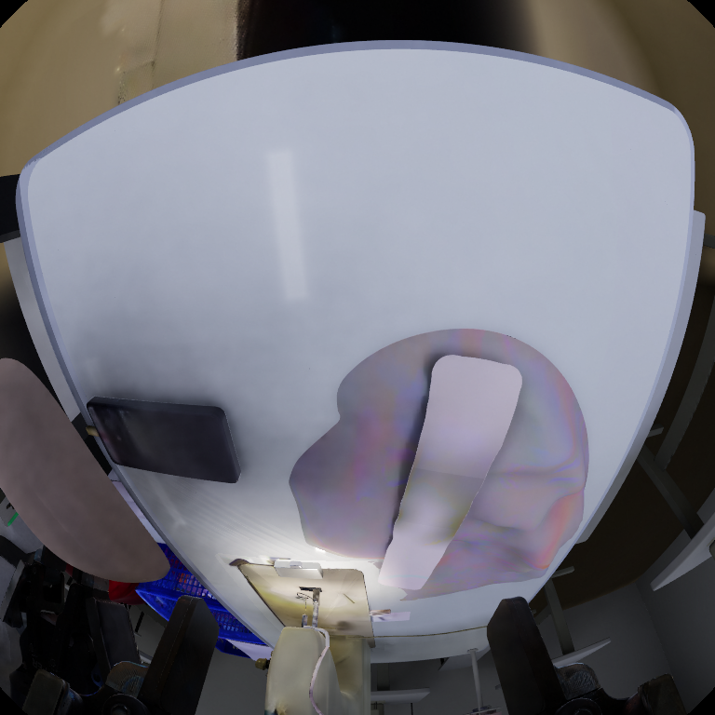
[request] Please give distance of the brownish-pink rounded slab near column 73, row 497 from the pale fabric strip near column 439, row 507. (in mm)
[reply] ~251 mm
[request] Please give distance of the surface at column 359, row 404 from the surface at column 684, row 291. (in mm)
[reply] ~772 mm
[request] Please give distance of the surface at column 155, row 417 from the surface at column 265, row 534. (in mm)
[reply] ~187 mm
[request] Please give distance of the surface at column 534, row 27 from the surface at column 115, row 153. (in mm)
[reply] ~1156 mm
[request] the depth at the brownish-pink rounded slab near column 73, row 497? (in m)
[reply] ~0.117 m
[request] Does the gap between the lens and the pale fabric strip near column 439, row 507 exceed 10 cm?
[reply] yes
